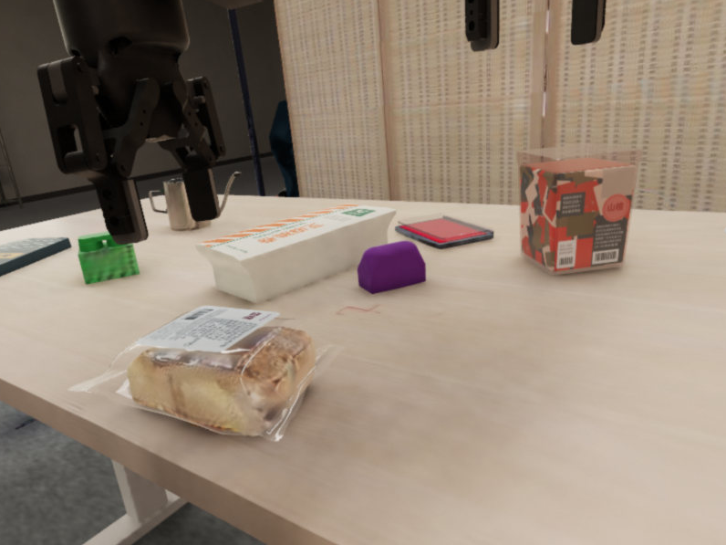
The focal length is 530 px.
The green toy block seen at (108, 263) and the red patterned container seen at (572, 216) are 0.523m apart.
Checking the green toy block seen at (108, 263) against pixel (68, 36), the one with less depth is pixel (68, 36).
The photo places pixel (110, 65) at a depth of 0.307m.
In this image, the depth of the red patterned container seen at (572, 216) is roughly 0.507m.
Compared with pixel (308, 273), pixel (114, 539) is farther from the lens by 0.562m.
The bread seen at (239, 351) lies at roughly 0.309m from the camera.
In the comparison between pixel (79, 34) and pixel (174, 52), the closer to the camera is pixel (79, 34).
The depth of pixel (156, 58) is 0.346m.
